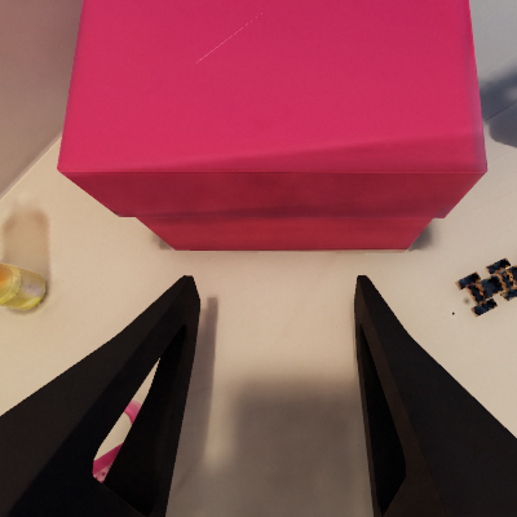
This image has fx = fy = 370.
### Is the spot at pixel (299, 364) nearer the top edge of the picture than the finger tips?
Nope

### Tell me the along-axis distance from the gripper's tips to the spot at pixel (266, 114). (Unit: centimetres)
1.0 centimetres

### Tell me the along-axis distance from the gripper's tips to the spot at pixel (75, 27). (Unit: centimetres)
9.6 centimetres

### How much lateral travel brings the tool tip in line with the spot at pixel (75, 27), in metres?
0.086 metres left

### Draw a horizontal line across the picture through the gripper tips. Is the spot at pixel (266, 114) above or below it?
Above

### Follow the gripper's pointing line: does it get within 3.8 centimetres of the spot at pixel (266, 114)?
Nope

